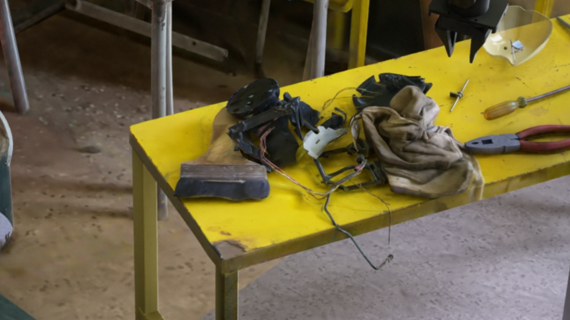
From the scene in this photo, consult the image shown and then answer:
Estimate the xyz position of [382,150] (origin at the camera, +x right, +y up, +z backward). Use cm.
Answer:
(13.6, 1.4, -283.3)

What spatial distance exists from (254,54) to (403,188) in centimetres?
110.9

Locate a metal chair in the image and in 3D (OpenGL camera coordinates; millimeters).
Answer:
(2, 19), at (-509, 254, -3658)

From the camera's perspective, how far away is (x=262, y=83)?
2.903 m

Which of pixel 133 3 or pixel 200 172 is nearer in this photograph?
pixel 200 172

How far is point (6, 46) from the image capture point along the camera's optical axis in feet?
12.092

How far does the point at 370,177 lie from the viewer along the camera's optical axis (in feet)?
9.269

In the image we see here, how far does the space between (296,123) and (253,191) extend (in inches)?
4.73

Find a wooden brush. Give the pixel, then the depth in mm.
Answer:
(227, 165), 2810 mm

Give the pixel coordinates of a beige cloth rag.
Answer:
(409, 161)

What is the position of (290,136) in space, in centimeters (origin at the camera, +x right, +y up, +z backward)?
(0.8, 3.3, -285.6)

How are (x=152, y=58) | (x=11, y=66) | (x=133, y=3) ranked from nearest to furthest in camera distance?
1. (x=152, y=58)
2. (x=11, y=66)
3. (x=133, y=3)

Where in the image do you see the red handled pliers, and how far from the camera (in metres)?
[493, 142], 2.890 metres

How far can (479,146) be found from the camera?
2880 millimetres

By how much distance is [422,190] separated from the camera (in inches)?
110.03

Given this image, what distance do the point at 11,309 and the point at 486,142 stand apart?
0.867m

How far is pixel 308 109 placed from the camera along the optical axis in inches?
116.00

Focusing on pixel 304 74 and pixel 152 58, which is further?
pixel 304 74

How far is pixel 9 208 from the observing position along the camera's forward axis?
342.4 cm

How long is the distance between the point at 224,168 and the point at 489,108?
1.361ft

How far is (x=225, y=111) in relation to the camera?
290.4 cm
